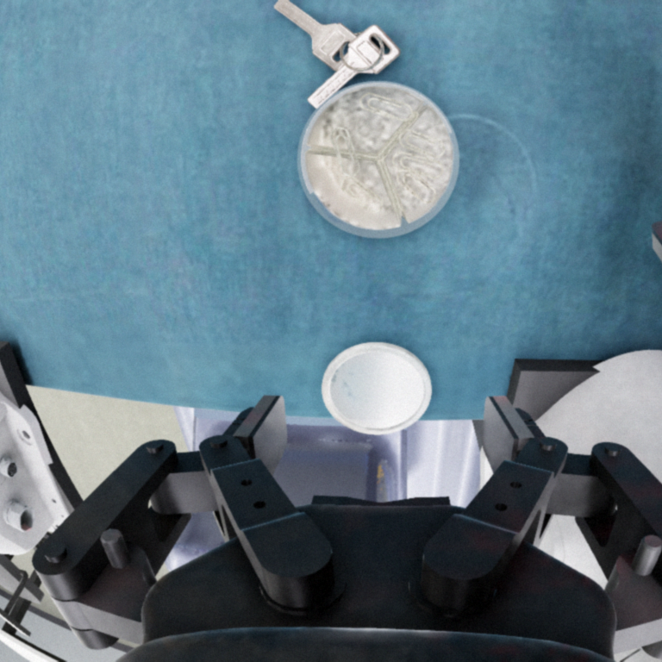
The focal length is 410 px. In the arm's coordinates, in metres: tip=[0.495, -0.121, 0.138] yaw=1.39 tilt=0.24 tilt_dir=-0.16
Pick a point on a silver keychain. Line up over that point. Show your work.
Silver keychain: at (327, 47)
Spot straight below the gripper: (385, 341)
Gap right in the picture ≈ -0.024 m
Gap up in the picture ≈ 0.140 m
Picture right, in the arm's axes = (cos(yaw), sin(yaw)) = (cos(1.39), sin(1.39)) = (0.180, 0.984)
Picture up, in the arm's axes = (-sin(yaw), cos(yaw)) = (-0.984, 0.180)
Move = gap right × picture right + gap up × picture up = -0.024 × (0.180, 0.984) + 0.140 × (-0.984, 0.180) = (-0.142, 0.002) m
New position = tip + move = (0.495, -0.121) + (-0.142, 0.002) = (0.353, -0.119) m
Length of the move = √((-0.142)² + 0.002²) = 0.142 m
Already lined up (within 0.02 m)? 0.142 ≥ 0.02, so no
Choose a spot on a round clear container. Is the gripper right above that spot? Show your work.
Round clear container: at (303, 177)
Spot straight below the gripper: (385, 341)
Gap right in the picture ≈ -0.031 m
Gap up in the picture ≈ 0.085 m
Picture right, in the arm's axes = (cos(yaw), sin(yaw)) = (cos(1.39), sin(1.39)) = (0.180, 0.984)
Picture up, in the arm's axes = (-sin(yaw), cos(yaw)) = (-0.984, 0.180)
Move = gap right × picture right + gap up × picture up = -0.031 × (0.180, 0.984) + 0.085 × (-0.984, 0.180) = (-0.089, -0.015) m
New position = tip + move = (0.495, -0.121) + (-0.089, -0.015) = (0.406, -0.136) m
Length of the move = √((-0.089)² + (-0.015)²) = 0.090 m
Lined up (within 0.02 m)? 0.090 ≥ 0.02, so no
